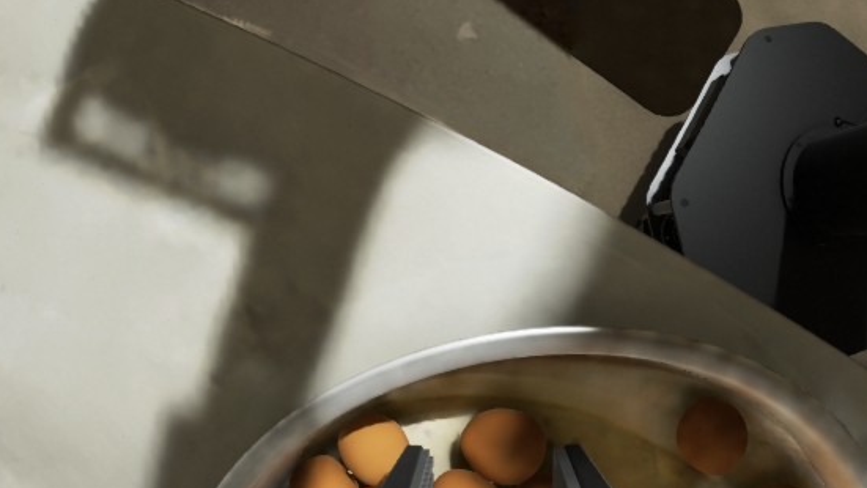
Question: Going 6.5 cm along the direction the fingers point: short of the orange-brown ball at [493, 454] still? Format: JSON
Answer: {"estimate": false}

Question: What lateral correction lines the TCP up with pixel [505, 463] in cm? Format: JSON Use signs: + is right.
Answer: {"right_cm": 0.5}

Question: How far does the arm still need to advance before the fingertips are even with pixel [505, 463] in cm? Format: JSON
Answer: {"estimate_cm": 3.4}

